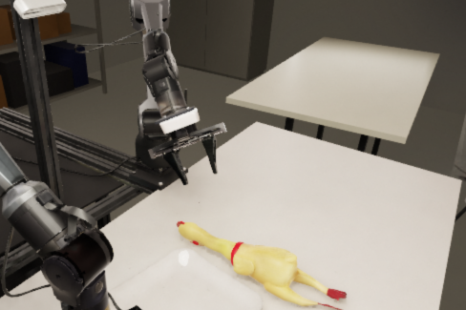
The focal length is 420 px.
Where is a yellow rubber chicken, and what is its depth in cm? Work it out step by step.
Pixel: (273, 261)
Opposite edges: (253, 278), (272, 247)
Size in the image = sqrt((272 - 253)**2 + (278 - 247)**2) = 36 px
True size ~ 7.0 cm
Distance = focal length * true size / size in the image = 420 * 7.0 / 36 = 81.7 cm
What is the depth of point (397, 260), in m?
0.908
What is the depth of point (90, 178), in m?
1.201
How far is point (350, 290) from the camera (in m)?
0.828
